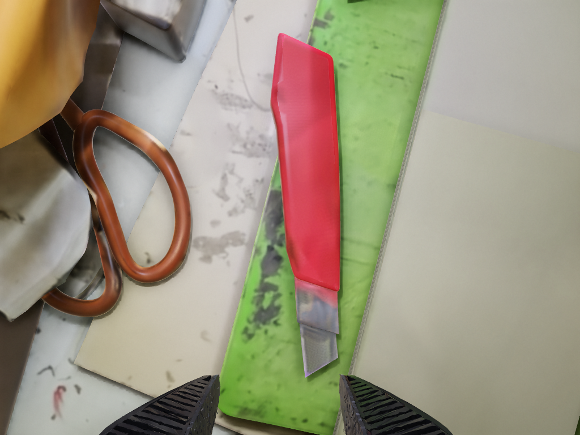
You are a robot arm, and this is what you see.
- So how far away from us is the brown handled scissors near (88,169) in this picture? Answer in a sentence.
- It's roughly 22.6 centimeters from the lens.
- What is the distance between the spot at (216,334) and the brown handled scissors near (88,169), measured point to point? Tell me briefly.
- Approximately 11.2 centimeters.
- What distance is the spot at (490,35) from the camera at? Tell me briefly.
- 23.0 centimeters from the camera.
- In this photo, does the spot at (507,110) lie less than 50 centimeters from the point the shot was taken from?
- yes
- What's the range from the camera to the spot at (346,233)? Tell me briefly.
- About 23.6 centimeters from the camera.
- I'd like to know the distance between the spot at (529,391) and the red utility knife near (304,179). Answer in a sentence.
- I get 16.8 centimeters.
